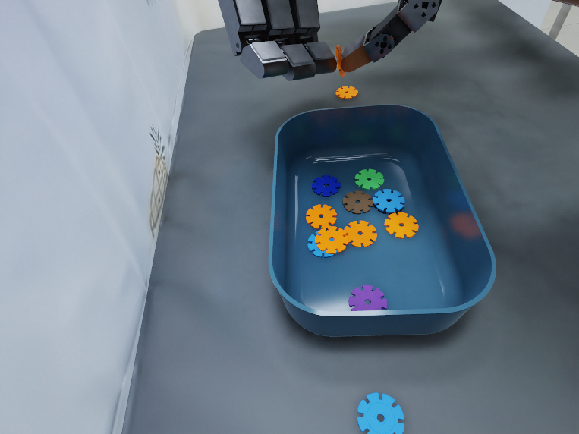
A straight line from the orange snowflake block at (354, 228) to the blue snowflake block at (369, 411) would be 16.0 cm long.
The blue storage tray at (448, 282) and the brown snowflake block at (356, 209) are 11.1 cm apart.
Going straight from the green snowflake block at (364, 178) to the surface at (275, 166) covers 11.5 cm.
The 3D distance between the surface at (556, 303) and the surface at (361, 382) comes to 17.3 cm.
By my estimate, the surface at (403, 23) is 31.1 cm from the camera.
Looking through the camera, the green snowflake block at (364, 178) is about 37.9 cm away.
In camera coordinates, the blue storage tray at (448, 282) has a depth of 29.1 cm.
In camera coordinates, the blue snowflake block at (369, 411) has a depth of 23.8 cm.
